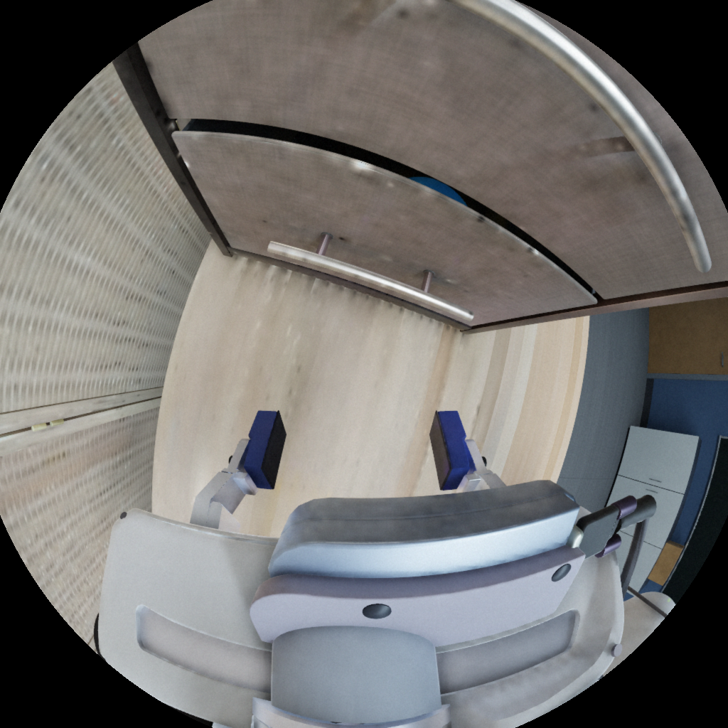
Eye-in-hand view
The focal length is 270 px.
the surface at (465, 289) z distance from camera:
9.7 inches
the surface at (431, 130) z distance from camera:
3.4 inches
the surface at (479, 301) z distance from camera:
10.4 inches
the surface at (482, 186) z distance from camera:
4.4 inches
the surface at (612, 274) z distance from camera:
4.9 inches
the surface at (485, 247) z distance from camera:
6.5 inches
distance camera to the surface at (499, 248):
6.2 inches
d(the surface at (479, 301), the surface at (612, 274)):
5.8 inches
